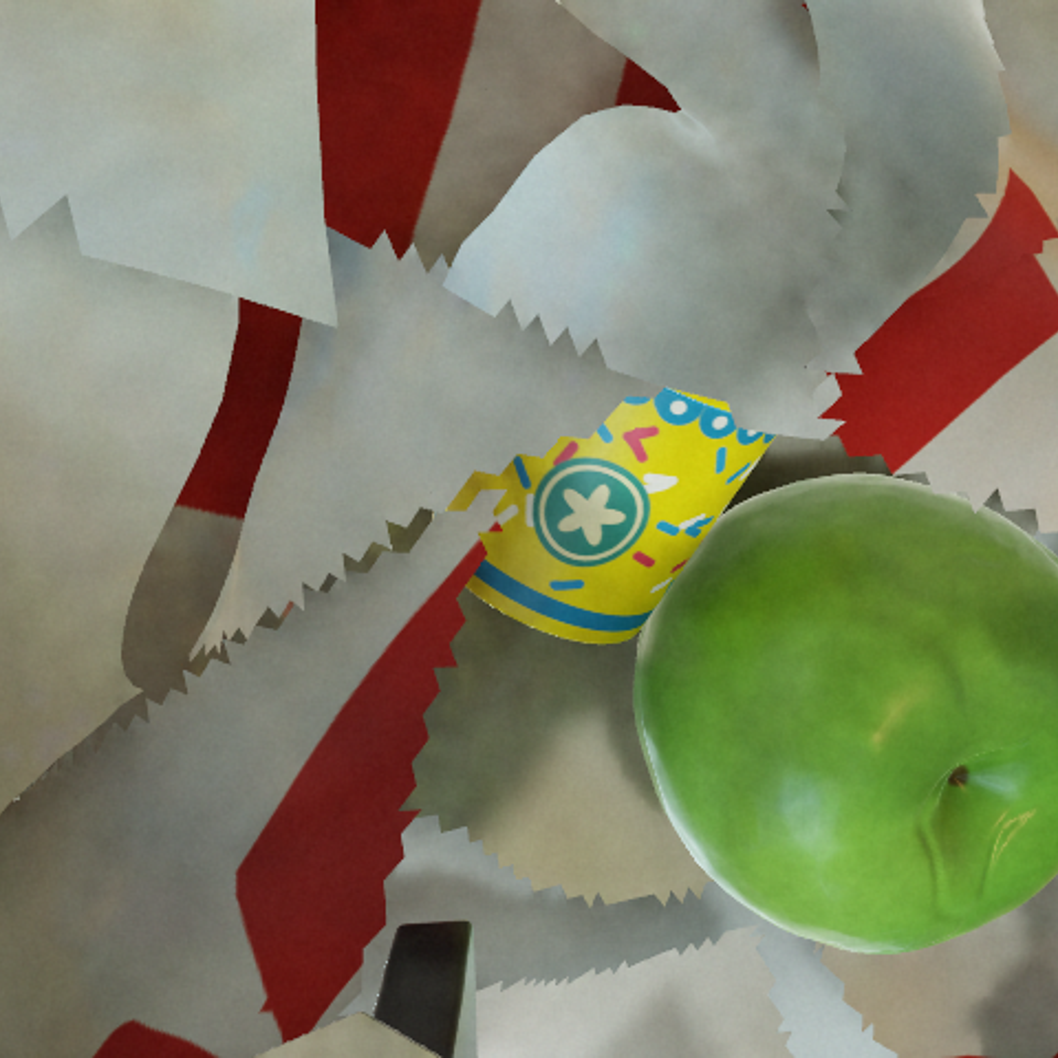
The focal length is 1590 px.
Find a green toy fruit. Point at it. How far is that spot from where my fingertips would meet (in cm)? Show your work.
Where the fingertips would meet: pixel (889, 942), depth ≈ 16.5 cm
Green toy fruit: pixel (920, 763), depth ≈ 22.9 cm
Forward = object depth - fingertip depth = 22.9 - 16.5 = 6.4 cm
Right of the fingertips ≈ 1.6 cm
Down from the fingertips ≈ -0.9 cm
Straight-line distance = √(forward² + right² + down²) = √(6.4² + 1.6² + (-0.9)²) = 6.7 cm
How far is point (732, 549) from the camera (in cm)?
25.2
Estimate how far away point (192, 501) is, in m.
0.242
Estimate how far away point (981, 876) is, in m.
0.246
